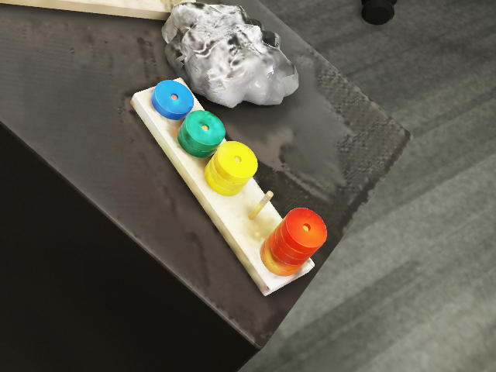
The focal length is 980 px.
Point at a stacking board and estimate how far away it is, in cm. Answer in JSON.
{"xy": [247, 211], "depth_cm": 82.1}
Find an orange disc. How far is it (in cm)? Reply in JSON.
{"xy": [267, 264], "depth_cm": 79.4}
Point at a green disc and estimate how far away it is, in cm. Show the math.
Position in the image: (215, 132)
Opposite edges: (187, 114), (218, 145)
Size in pixels = √((218 - 187)² + (145 - 114)²) = 44 px
Real size ≈ 3.7 cm
Distance = focal length · real size / size in pixels = 980 · 3.7 / 44 = 82.4 cm
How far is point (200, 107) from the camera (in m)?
0.860
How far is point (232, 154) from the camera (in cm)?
80.6
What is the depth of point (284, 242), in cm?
76.8
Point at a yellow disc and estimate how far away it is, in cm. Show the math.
Position in the image: (249, 166)
Opposite edges: (219, 146), (251, 178)
Size in pixels = √((251 - 219)² + (178 - 146)²) = 45 px
Real size ≈ 3.7 cm
Distance = focal length · real size / size in pixels = 980 · 3.7 / 45 = 80.6 cm
